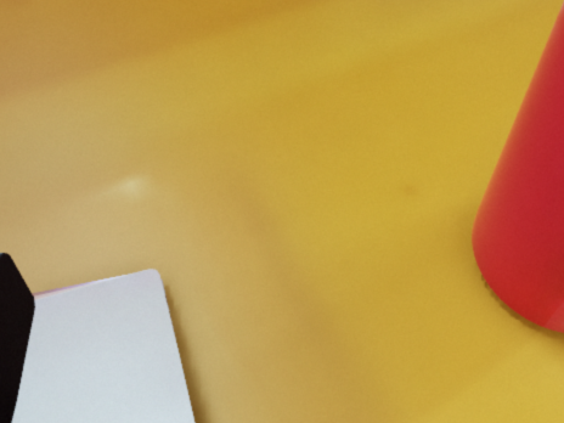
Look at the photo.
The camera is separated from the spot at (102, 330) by 0.226 m.
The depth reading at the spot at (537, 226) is 0.204 m.
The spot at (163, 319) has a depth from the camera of 0.228 m.
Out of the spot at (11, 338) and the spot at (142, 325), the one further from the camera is the spot at (142, 325).
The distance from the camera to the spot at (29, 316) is 0.116 m.
